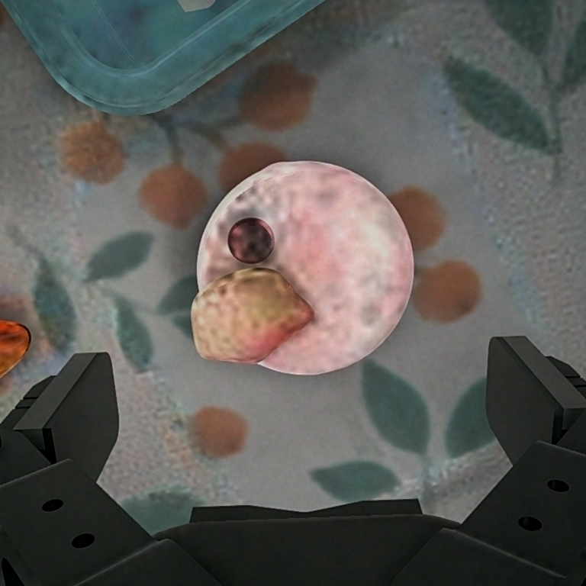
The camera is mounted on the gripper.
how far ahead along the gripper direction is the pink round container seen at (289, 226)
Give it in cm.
4.3
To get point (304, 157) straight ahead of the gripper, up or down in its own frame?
up
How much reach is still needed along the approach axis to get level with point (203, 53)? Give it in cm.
2.5
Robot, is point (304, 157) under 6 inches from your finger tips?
Yes.
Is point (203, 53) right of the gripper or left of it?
left
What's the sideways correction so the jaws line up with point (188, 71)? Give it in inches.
left 1.1
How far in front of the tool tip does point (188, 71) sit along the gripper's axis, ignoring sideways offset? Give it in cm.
2.5
